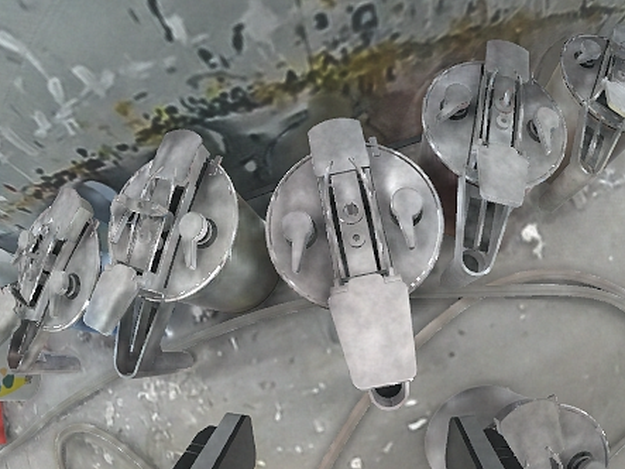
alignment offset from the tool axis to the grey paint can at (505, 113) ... Right 10.5 cm / up 13.4 cm.
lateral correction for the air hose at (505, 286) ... Right.
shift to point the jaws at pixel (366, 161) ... Right 0.7 cm / up 9.8 cm.
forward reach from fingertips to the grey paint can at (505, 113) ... 14.0 cm.
